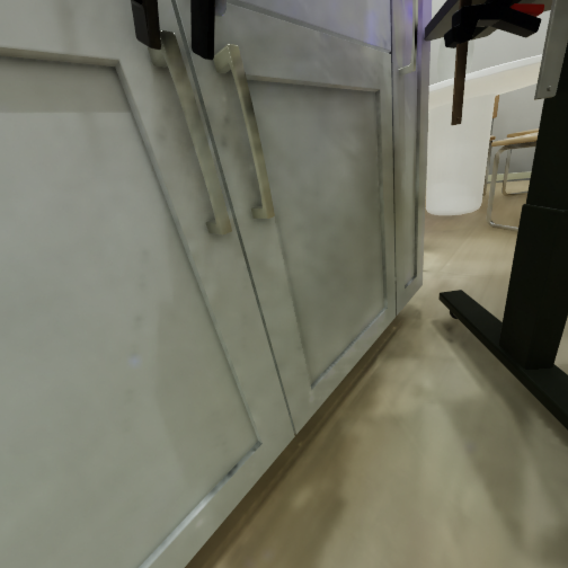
Which is the more distant of the surface at (167, 122) and the narrow cabinet door seen at (407, 63)?
Answer: narrow cabinet door seen at (407, 63)
What distance separates the surface at (551, 324) from the camera, in cm?
Answer: 41.7
Which lies at the greater depth: the surface at (72, 444) or the surface at (212, 482)?
Answer: surface at (212, 482)
How far is the surface at (14, 267) from where the picture was taken, in cm?
Answer: 18.8
I'm wondering how far the surface at (538, 167) is from the narrow cabinet door seen at (407, 63). Report lengths in cm.
Answer: 34.4
